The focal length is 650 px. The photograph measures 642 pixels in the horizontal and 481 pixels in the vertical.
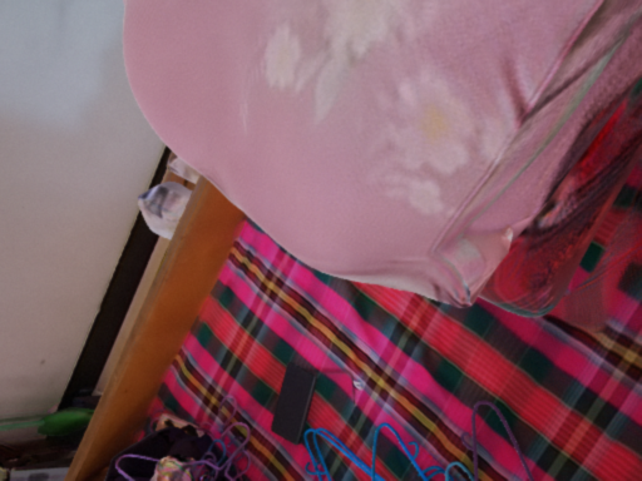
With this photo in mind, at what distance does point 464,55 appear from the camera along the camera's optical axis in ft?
1.996

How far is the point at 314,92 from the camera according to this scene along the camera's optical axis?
653mm

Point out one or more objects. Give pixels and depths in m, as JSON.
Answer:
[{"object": "black phone", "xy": [286, 425], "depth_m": 1.254}]

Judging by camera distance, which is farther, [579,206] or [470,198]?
[579,206]

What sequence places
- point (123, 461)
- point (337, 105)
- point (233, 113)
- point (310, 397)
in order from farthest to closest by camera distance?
point (123, 461) > point (310, 397) > point (233, 113) > point (337, 105)

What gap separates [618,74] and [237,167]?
0.432 metres

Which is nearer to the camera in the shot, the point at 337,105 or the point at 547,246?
the point at 337,105

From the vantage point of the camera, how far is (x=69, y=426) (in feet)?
8.040

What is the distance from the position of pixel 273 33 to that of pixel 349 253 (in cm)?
24.8

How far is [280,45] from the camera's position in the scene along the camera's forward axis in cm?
66.8

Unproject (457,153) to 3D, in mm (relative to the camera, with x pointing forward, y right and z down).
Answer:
(646, 136, -87)

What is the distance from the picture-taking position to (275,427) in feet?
4.170

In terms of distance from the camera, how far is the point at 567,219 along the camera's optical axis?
808 millimetres

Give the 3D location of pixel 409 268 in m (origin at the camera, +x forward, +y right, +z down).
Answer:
(0.729, 0.100, 0.032)

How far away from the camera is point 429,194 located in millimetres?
668

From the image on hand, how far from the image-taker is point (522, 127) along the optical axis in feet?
2.070

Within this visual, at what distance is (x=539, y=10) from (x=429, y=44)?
0.333ft

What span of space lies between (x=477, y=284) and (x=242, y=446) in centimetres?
71.8
